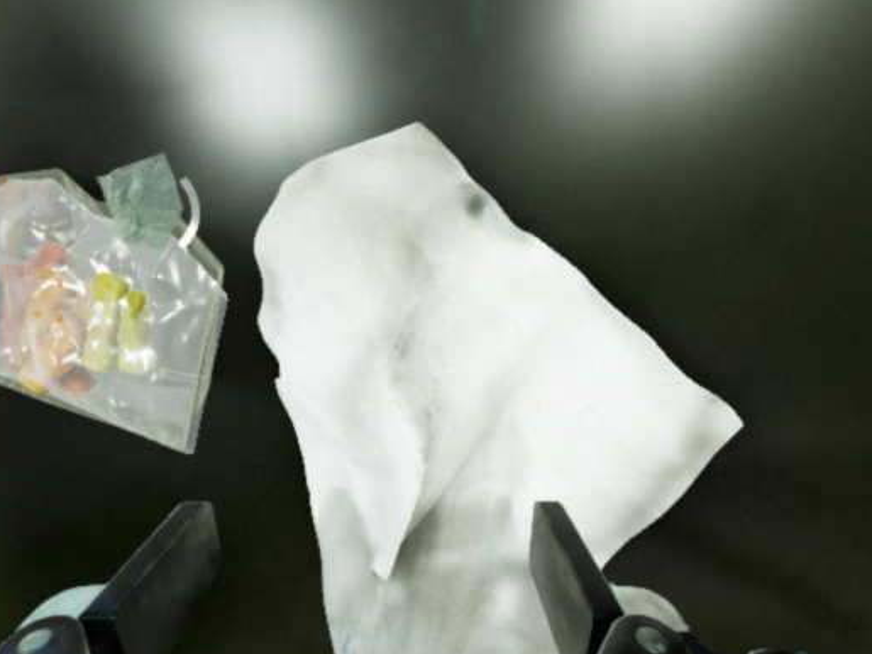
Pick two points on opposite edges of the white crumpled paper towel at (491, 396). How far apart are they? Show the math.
True size ≈ 12.7 cm
Opposite edges: (323, 580), (593, 286)
Size in the image = √((593 − 323)² + (580 − 286)²) = 399 px
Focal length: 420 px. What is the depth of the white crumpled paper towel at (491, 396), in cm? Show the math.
Depth = focal length × true size ÷ size in the image = 420 × 12.7 ÷ 399 = 13.4 cm
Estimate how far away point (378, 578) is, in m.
0.130
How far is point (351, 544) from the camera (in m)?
0.142
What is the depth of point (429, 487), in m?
0.112
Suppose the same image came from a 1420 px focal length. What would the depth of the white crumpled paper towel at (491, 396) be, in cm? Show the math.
Depth = focal length × true size ÷ size in the image = 1420 × 12.7 ÷ 399 = 45.2 cm
